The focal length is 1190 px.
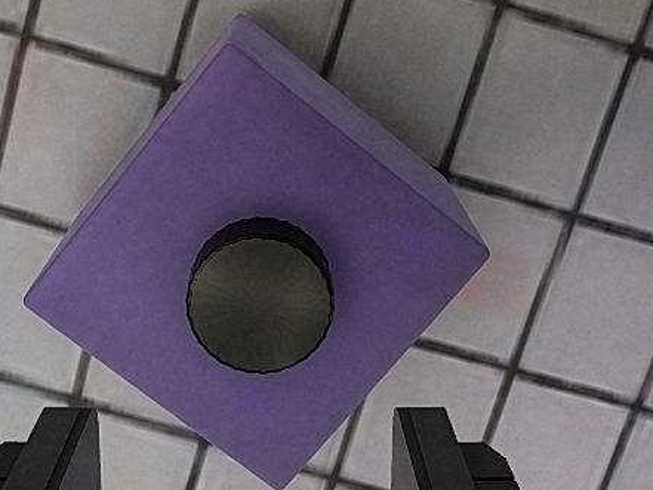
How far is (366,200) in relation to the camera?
24.6cm

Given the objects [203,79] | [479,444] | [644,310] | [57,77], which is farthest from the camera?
[644,310]

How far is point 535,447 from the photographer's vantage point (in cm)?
34.2

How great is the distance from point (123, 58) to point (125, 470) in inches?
4.61

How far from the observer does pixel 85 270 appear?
0.815 ft

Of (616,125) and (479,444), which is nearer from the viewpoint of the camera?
(479,444)

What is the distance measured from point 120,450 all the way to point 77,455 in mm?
192

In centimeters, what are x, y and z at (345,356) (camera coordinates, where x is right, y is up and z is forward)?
(0.4, -2.4, 25.6)

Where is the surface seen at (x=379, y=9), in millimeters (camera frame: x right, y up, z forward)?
(14, 61, 306)

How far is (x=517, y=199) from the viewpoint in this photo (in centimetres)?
32.1

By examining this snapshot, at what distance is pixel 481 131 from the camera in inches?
12.43

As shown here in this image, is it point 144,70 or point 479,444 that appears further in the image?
point 144,70

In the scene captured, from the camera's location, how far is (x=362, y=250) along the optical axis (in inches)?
9.82

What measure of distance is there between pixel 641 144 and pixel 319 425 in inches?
4.82

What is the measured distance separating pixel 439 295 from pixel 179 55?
10.2 cm

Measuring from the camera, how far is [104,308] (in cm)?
25.1

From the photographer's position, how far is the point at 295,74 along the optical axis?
0.887ft
